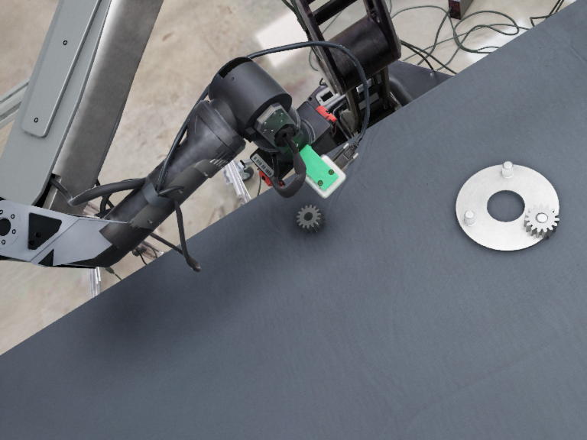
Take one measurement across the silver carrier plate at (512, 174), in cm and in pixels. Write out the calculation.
Real span ≈ 13.9 cm
Edge pixels: (483, 247), (528, 168)
Span in the image = √((528 − 483)² + (247 − 168)²) = 91 px
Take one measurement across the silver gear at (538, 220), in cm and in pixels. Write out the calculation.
Real span ≈ 4.4 cm
Edge pixels: (524, 219), (558, 223)
Span in the image = √((558 − 524)² + (223 − 219)²) = 34 px
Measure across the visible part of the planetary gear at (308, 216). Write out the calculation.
Real span ≈ 4.4 cm
Edge pixels: (301, 207), (317, 228)
Span in the image = √((317 − 301)² + (228 − 207)²) = 26 px
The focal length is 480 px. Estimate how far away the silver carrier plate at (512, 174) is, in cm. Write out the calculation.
Depth = focal length × real span / span in the image = 480 × 13.9 / 91 = 73.3 cm
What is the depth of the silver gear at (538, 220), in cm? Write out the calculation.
Depth = focal length × real span / span in the image = 480 × 4.4 / 34 = 62.1 cm
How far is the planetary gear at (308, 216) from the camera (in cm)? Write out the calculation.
Depth = focal length × real span / span in the image = 480 × 4.4 / 26 = 81.2 cm
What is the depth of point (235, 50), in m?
2.38
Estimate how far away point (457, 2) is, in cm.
189.3
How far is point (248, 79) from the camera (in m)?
0.47
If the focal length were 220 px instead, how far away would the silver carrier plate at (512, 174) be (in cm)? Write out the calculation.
Depth = focal length × real span / span in the image = 220 × 13.9 / 91 = 33.6 cm
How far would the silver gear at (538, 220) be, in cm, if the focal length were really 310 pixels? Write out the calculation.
Depth = focal length × real span / span in the image = 310 × 4.4 / 34 = 40.1 cm
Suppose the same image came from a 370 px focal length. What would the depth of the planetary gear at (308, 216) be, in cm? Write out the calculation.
Depth = focal length × real span / span in the image = 370 × 4.4 / 26 = 62.6 cm
